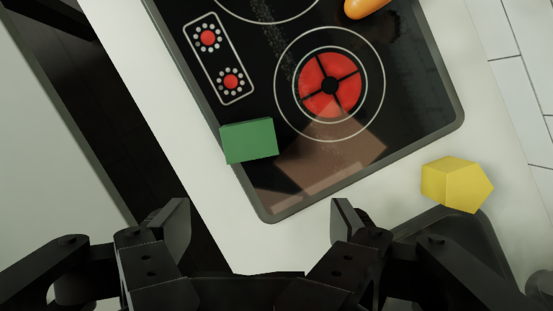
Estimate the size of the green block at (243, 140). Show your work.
Physical size ≈ 3.7 cm
Edge pixels: (222, 145), (275, 135)
Size in the image = √((275 - 222)² + (145 - 135)²) = 54 px
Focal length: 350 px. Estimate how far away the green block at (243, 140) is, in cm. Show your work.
Distance from the camera = focal length · physical size / size in the image = 350 · 3.7 / 54 = 24.0 cm
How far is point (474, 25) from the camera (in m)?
0.285
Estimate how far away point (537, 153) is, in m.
0.290
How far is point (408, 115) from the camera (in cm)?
28.8
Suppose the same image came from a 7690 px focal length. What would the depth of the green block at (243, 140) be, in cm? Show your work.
Distance from the camera = focal length · physical size / size in the image = 7690 · 3.7 / 54 = 526.9 cm
